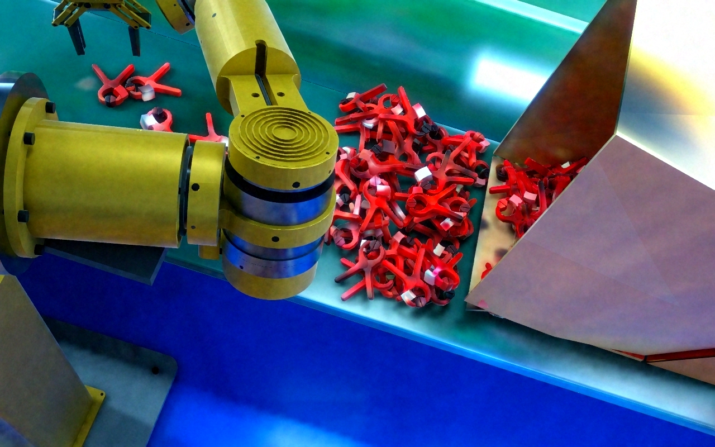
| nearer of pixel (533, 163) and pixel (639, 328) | Pixel (639, 328). |
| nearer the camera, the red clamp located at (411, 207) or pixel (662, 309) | Pixel (662, 309). |
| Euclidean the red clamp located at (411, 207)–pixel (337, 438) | 77 centimetres. |
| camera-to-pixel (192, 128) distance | 126 centimetres. |
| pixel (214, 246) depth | 69 centimetres. |
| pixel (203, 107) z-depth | 129 centimetres. |
